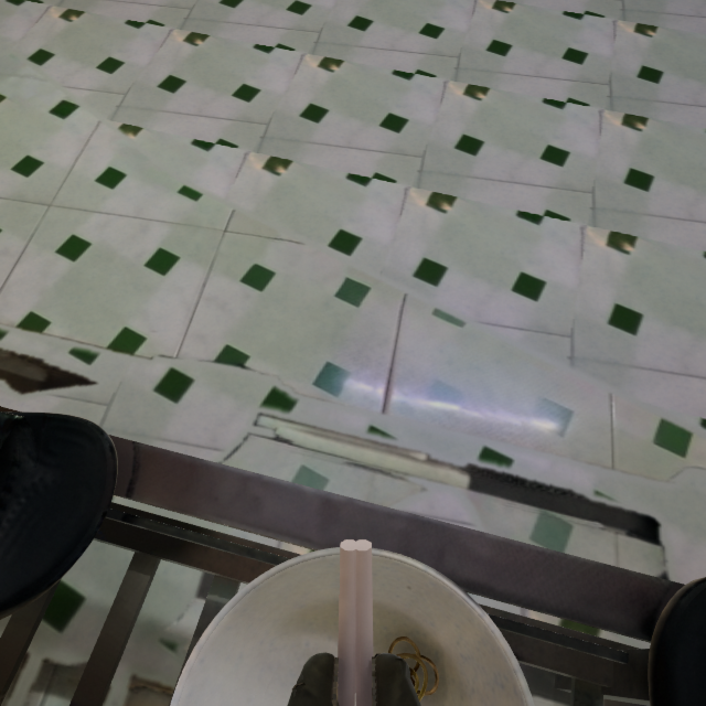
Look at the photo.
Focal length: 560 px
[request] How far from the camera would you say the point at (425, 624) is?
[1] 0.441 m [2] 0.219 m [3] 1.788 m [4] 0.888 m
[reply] 2
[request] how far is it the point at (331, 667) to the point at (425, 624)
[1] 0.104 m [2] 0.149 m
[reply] 2
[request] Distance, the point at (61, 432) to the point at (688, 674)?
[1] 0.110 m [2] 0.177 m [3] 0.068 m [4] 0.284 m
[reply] 4
